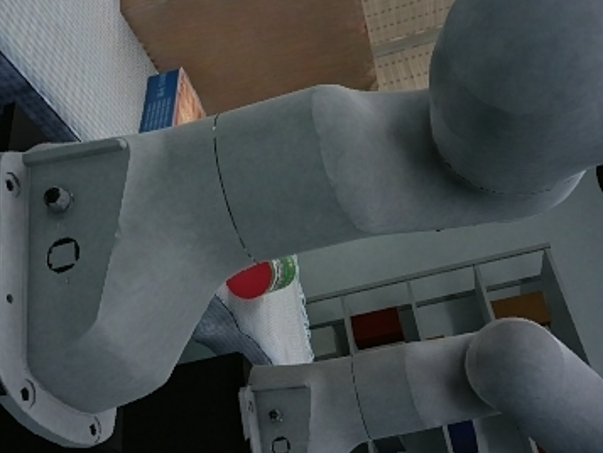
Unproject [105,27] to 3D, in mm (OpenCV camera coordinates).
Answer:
(-206, -208, 685)

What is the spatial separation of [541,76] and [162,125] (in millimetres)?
457

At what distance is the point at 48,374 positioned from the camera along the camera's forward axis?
0.392 meters

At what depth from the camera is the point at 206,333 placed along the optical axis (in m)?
0.927

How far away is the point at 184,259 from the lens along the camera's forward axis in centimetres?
42.5

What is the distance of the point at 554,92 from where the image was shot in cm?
32.8

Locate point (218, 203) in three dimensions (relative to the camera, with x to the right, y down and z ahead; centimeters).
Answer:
(-5.3, -1.5, 42.2)

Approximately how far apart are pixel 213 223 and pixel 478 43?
0.192 metres

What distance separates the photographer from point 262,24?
0.796 meters

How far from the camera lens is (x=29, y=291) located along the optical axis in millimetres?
404

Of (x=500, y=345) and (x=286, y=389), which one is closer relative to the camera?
(x=500, y=345)

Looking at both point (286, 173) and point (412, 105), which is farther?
point (412, 105)

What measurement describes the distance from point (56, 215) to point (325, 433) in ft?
1.696

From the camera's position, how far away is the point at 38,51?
1.714ft

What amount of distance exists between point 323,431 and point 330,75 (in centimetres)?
45.8

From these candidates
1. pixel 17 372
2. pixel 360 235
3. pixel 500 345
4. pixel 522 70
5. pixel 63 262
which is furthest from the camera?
pixel 500 345

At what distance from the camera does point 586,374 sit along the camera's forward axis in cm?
78.8

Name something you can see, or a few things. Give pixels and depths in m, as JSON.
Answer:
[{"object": "green chips can", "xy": [286, 276], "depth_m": 1.010}]
